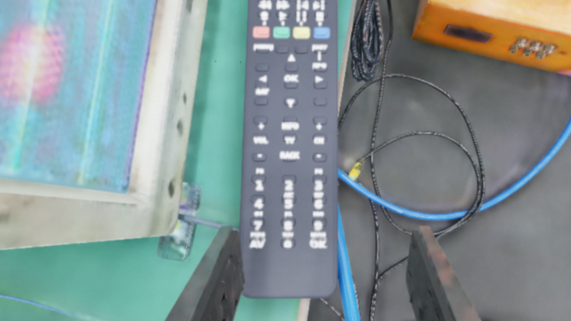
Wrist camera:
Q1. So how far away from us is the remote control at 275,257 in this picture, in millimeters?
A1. 171 mm.

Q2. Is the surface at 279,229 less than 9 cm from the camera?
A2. Nope.

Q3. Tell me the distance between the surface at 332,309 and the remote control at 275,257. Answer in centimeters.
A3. 21.2 cm.

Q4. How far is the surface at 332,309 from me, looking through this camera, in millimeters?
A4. 349 mm.

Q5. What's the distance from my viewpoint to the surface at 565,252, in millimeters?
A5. 335 mm.

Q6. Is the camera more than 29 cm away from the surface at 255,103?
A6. Nope.

